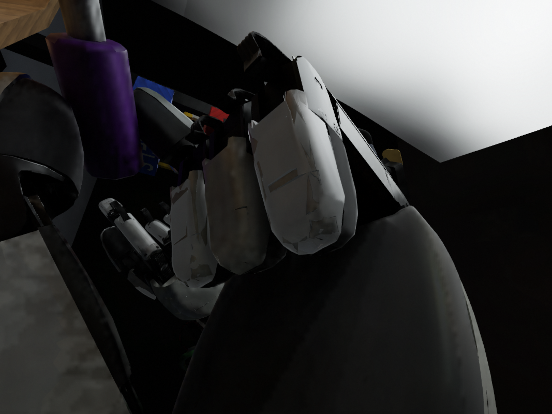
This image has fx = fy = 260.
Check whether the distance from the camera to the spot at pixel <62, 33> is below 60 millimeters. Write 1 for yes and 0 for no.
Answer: 0
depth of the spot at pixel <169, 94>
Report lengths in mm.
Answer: 161 millimeters.
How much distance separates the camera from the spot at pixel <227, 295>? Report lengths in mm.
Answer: 105 millimeters.
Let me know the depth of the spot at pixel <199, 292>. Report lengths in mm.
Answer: 271 millimeters.
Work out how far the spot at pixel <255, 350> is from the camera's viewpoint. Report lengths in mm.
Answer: 73 millimeters.
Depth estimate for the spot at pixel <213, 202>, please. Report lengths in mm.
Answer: 62 millimeters.
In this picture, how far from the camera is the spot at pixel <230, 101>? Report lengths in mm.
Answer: 80 millimeters.
